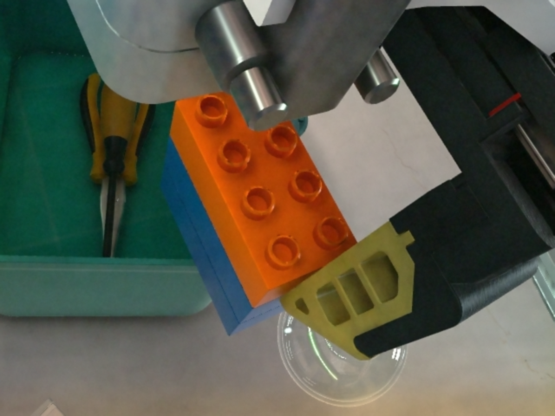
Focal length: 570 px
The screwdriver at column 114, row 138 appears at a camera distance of 15.4in.
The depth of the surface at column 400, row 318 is 5.0in.
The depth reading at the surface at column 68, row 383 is 13.6in.
